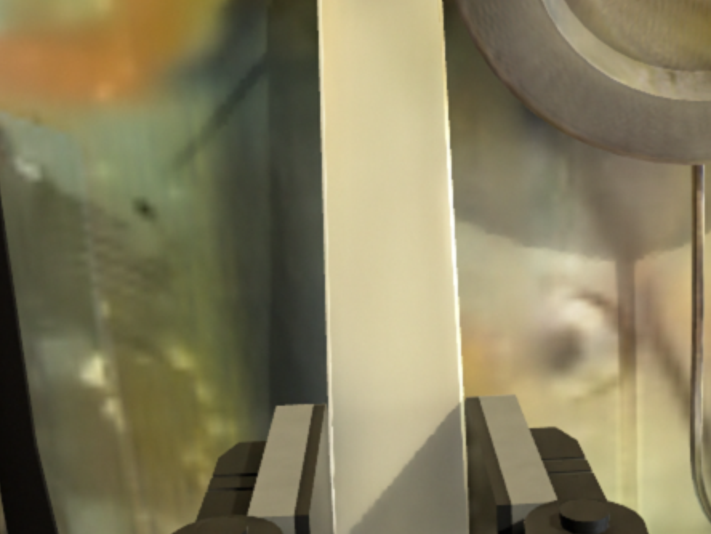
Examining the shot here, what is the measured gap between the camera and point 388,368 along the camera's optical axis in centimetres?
15.2

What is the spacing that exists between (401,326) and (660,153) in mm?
113

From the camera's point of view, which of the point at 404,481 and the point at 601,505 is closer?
the point at 601,505

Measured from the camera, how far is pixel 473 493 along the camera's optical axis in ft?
0.485

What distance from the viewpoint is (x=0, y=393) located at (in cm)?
27.5

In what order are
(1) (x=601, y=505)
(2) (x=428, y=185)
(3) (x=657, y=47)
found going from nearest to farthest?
(1) (x=601, y=505) → (2) (x=428, y=185) → (3) (x=657, y=47)

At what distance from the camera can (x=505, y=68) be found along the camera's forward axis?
234mm

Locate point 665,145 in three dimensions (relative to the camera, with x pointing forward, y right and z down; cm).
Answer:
(23.9, 6.7, -2.6)

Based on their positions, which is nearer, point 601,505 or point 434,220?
point 601,505

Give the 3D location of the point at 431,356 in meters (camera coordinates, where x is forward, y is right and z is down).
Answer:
(0.152, 0.010, 0.012)

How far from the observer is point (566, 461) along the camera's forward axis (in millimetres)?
138

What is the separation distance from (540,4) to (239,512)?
5.31 inches

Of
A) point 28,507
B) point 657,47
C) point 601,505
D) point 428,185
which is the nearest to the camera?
point 601,505

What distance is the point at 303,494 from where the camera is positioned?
124 mm

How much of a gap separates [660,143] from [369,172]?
11.4 cm

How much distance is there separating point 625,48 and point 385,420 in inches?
4.71

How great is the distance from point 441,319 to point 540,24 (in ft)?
0.325

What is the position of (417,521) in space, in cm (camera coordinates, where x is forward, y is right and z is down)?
(15.7, 0.9, 3.6)

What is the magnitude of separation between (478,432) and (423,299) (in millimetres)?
21

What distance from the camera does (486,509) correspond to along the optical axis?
131mm

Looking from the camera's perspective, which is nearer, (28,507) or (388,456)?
(388,456)

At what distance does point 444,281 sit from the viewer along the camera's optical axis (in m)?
0.149

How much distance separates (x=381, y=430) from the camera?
154mm
